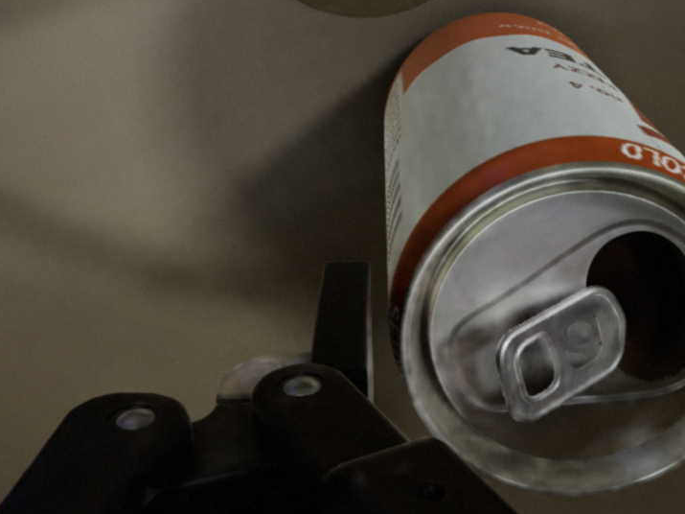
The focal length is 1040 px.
> Report the depth value at the spot at (5, 288). I need it in m. No need to be exact.
Close to 0.30 m.
> Work out how far the spot at (5, 288) is from the spot at (583, 133). I need it in m. No need to be exact.
Around 0.20 m, point to point.
> At what distance from the camera does the spot at (639, 385) appear, in m? No need to be exact.
Maybe 0.16 m.
> From where this photo was taken, how far away is the spot at (251, 491), in m? No need to be exact.
Estimated at 0.11 m.
> Determine whether the spot at (424, 207) or the spot at (340, 93) is closer to the camera.
That would be the spot at (424, 207).
> What depth would a depth sensor at the camera report for the spot at (583, 133), in m? No need to be exact.
The spot at (583, 133) sits about 0.15 m away.
> Give me the depth of the spot at (75, 182). I need it in m. No need to be exact.
That's 0.29 m.
> I'd like to know the distance between the spot at (340, 93) and the spot at (424, 207). I need it in m. No need to be exact.
approx 0.12 m
